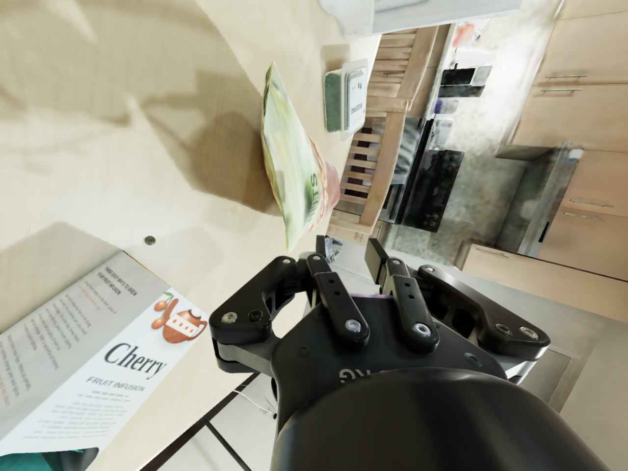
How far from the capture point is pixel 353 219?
172.4 cm

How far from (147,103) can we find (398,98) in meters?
0.773

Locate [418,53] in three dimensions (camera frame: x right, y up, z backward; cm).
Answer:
(36.5, 63.5, -68.8)

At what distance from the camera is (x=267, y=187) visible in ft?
1.112

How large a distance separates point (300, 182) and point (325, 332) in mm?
161

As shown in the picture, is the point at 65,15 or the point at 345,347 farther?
the point at 65,15

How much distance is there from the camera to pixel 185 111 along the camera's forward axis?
203 mm

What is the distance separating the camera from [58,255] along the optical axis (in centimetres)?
15.7

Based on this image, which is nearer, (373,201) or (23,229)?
(23,229)

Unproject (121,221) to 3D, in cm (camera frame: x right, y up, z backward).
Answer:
(-18.0, 1.4, -18.4)

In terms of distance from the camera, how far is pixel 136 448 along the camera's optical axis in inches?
10.46

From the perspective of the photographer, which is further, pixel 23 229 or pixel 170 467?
pixel 170 467

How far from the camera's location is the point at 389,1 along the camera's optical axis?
38.4cm

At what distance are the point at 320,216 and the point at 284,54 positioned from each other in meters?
0.248

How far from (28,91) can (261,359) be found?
22.0cm

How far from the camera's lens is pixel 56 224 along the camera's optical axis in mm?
152

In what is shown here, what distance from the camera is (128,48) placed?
0.516 feet
